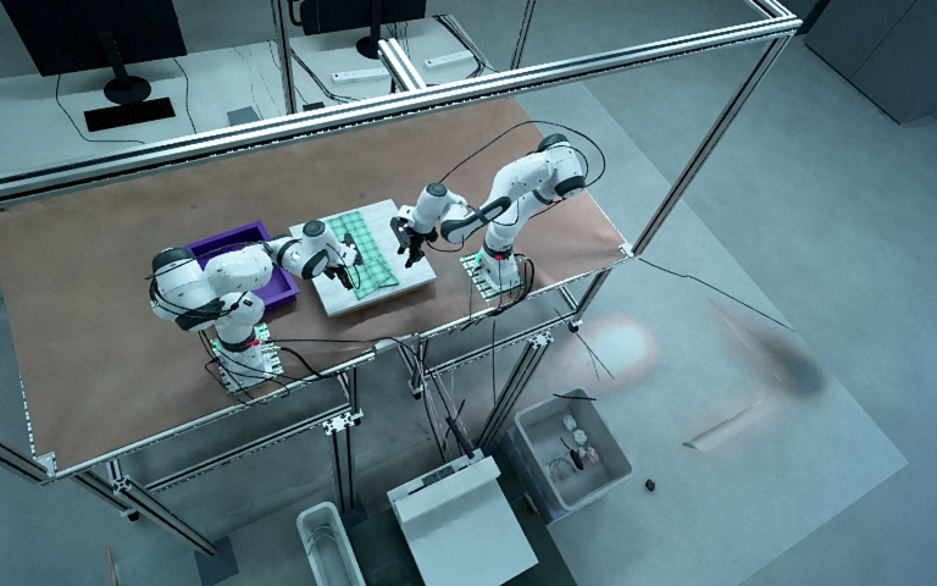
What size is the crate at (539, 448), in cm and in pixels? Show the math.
Real size ~ 45.4 cm
Opposite edges: (545, 399), (599, 495)
Apparent size = sqrt((599 - 545)**2 + (495 - 399)**2) = 110 px
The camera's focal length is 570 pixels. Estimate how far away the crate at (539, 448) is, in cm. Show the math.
Depth = focal length * real size / apparent size = 570 * 45.4 / 110 = 235.3 cm
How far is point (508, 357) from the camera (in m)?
3.068
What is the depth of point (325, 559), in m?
2.227
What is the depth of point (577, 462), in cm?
256.3
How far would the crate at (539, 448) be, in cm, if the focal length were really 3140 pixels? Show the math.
Depth = focal length * real size / apparent size = 3140 * 45.4 / 110 = 1296.0 cm
